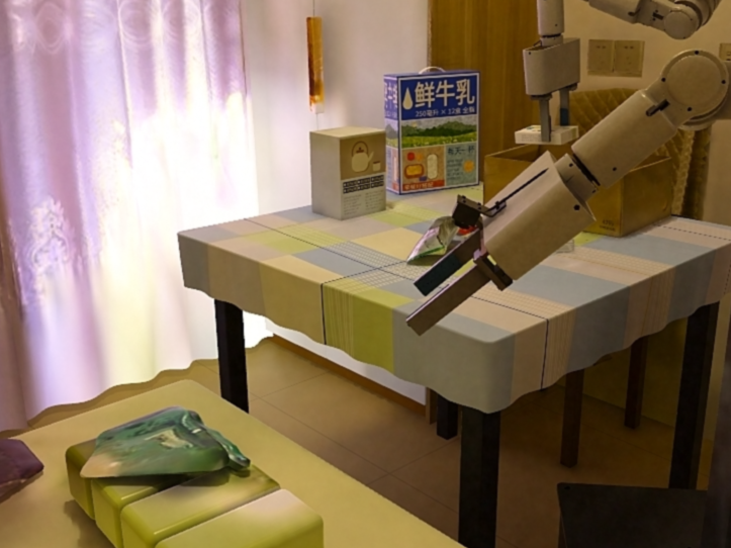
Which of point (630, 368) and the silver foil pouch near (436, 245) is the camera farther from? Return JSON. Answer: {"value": "point (630, 368)"}
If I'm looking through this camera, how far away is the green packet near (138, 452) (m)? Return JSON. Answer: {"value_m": 1.20}
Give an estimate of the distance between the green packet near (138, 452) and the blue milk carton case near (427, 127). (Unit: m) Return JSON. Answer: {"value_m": 1.13}
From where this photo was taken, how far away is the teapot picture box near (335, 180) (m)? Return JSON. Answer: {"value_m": 1.82}
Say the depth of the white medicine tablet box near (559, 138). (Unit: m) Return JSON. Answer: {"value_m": 1.73}
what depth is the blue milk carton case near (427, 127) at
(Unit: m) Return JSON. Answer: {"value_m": 2.04}
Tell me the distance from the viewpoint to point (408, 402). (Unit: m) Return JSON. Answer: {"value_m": 2.58}
